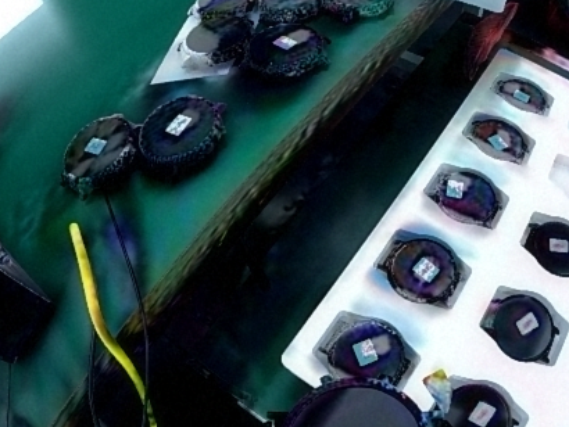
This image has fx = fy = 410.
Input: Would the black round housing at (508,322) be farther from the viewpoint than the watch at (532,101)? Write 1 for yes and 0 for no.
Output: 0
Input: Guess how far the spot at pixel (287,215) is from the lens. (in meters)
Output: 1.042 metres
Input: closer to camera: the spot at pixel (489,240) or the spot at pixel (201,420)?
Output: the spot at pixel (489,240)
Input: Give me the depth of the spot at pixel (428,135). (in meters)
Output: 0.355 metres
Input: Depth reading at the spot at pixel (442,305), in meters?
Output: 0.243 metres
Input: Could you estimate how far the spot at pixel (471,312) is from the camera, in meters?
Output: 0.224 metres
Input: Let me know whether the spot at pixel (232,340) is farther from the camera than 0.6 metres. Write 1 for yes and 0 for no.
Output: 0
